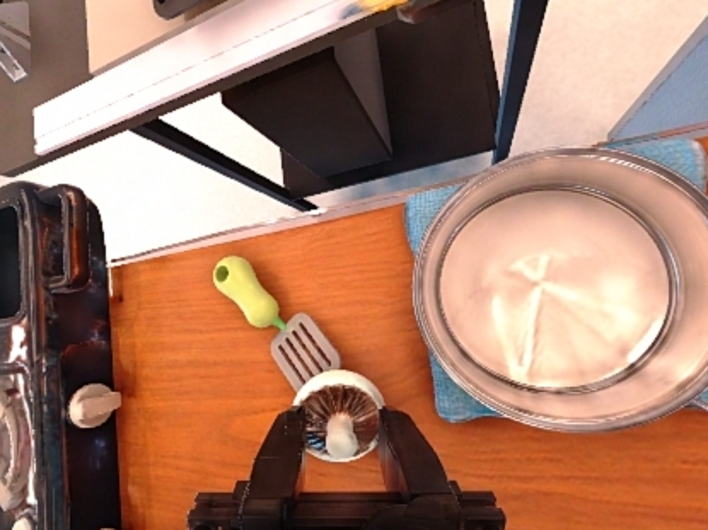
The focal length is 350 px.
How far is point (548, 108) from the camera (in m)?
0.790
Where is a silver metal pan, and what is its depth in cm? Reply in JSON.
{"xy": [604, 253], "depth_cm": 13.8}
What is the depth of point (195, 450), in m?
0.223
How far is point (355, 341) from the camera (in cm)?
18.7
